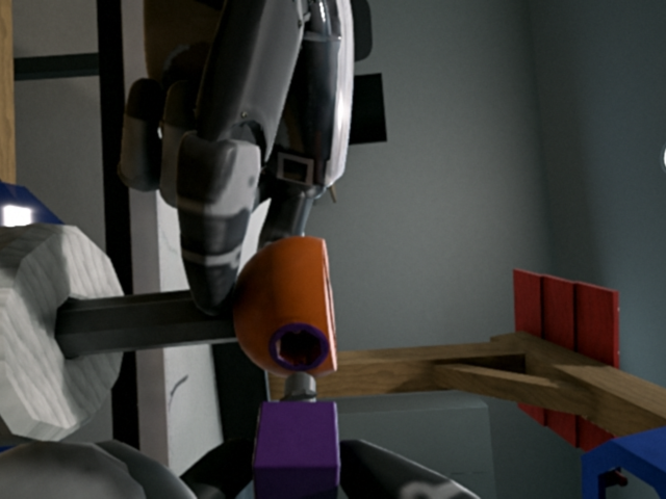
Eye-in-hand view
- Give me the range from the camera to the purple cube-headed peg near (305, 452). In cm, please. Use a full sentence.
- The camera is separated from the purple cube-headed peg near (305, 452) by 8.8cm.
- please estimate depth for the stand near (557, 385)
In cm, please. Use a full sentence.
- Relative to the camera, the stand near (557, 385) sits at a depth of 29.5cm.
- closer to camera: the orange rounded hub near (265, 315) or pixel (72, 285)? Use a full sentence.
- The orange rounded hub near (265, 315) and pixel (72, 285) differ in depth, and the closer of them is the orange rounded hub near (265, 315).
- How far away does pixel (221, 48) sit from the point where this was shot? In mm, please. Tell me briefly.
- Measured from the camera, pixel (221, 48) is 116mm away.
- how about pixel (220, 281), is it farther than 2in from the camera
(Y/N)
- Y
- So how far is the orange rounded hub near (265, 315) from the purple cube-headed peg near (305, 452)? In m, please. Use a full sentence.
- Between the orange rounded hub near (265, 315) and the purple cube-headed peg near (305, 452), the distance is 0.048m.
